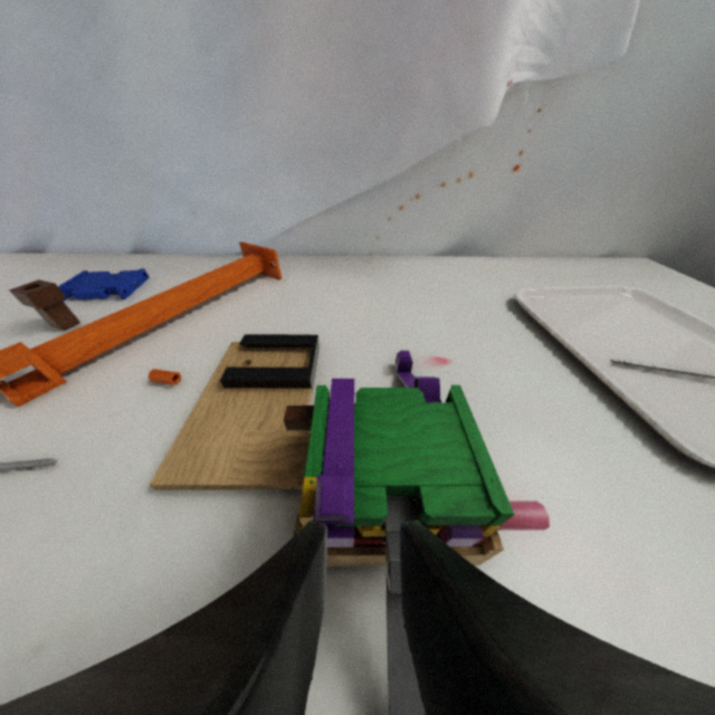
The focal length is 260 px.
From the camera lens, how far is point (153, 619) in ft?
0.402

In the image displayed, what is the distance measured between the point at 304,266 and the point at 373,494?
0.405m

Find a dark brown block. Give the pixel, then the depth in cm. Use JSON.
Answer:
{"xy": [45, 301], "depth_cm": 26.8}

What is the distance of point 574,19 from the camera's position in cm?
28.6

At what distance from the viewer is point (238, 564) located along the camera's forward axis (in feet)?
0.454

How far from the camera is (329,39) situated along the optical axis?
28.4 cm

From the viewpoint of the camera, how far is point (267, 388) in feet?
0.721

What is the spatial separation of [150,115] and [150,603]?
494 millimetres

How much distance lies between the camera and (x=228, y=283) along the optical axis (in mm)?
348

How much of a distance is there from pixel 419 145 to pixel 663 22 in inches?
12.16

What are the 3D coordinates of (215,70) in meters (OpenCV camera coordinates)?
(-0.165, -0.333, 0.297)

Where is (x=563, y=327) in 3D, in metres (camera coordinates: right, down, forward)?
(0.243, -0.035, 0.301)

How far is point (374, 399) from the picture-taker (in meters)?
0.144

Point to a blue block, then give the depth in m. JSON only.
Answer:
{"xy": [72, 287], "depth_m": 0.341}

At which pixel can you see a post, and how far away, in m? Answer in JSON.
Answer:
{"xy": [49, 369], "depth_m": 0.221}

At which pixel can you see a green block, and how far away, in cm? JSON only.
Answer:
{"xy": [389, 451], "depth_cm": 12.0}

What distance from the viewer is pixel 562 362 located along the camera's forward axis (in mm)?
263

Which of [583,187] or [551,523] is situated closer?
[551,523]

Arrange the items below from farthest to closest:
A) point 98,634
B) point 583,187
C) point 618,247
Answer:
point 618,247 → point 583,187 → point 98,634

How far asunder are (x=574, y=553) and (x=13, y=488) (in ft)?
1.135

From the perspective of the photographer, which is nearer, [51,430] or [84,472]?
[84,472]
